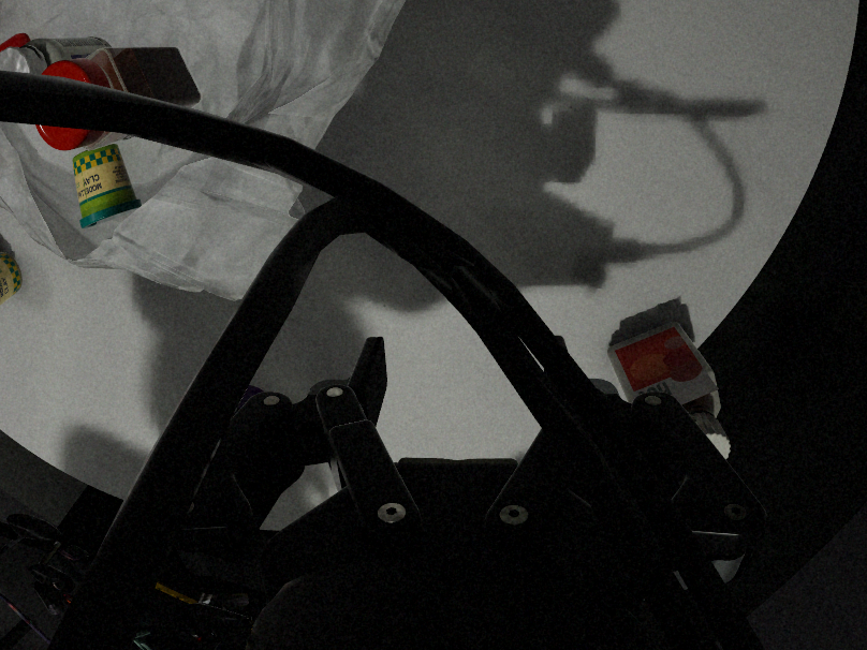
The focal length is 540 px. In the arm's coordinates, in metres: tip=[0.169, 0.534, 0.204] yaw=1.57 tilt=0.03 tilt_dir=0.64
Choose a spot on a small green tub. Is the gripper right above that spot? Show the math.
Small green tub: at (90, 171)
Going straight down, the gripper lands at: (466, 238)
Offset right in the picture ~ -0.235 m
Offset up in the picture ~ 0.061 m
Picture right, in the arm's axes = (cos(yaw), sin(yaw)) = (cos(1.57), sin(1.57)) = (0.001, 1.000)
Picture up, in the arm's axes = (-sin(yaw), cos(yaw)) = (-1.000, 0.001)
Move = offset right * picture right + offset up * picture up = -0.235 * (0.001, 1.000) + 0.061 * (-1.000, 0.001) = (-0.061, -0.235) m
New position = tip + move = (0.169, 0.534) + (-0.061, -0.235) = (0.108, 0.299) m
Length of the move = sqrt((-0.061)**2 + (-0.235)**2) = 0.243 m
Lined up (within 0.02 m)? 0.243 >= 0.02, so no
